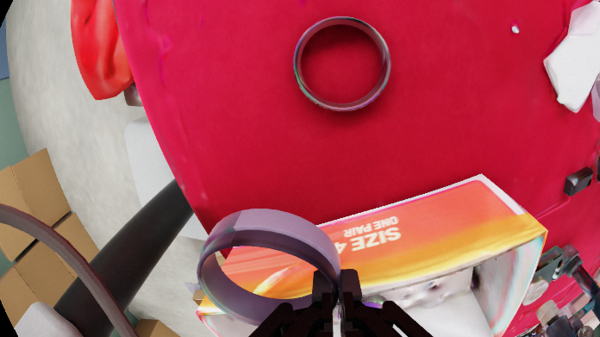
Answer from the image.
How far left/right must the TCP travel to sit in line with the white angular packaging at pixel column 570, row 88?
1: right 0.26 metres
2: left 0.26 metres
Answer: 1
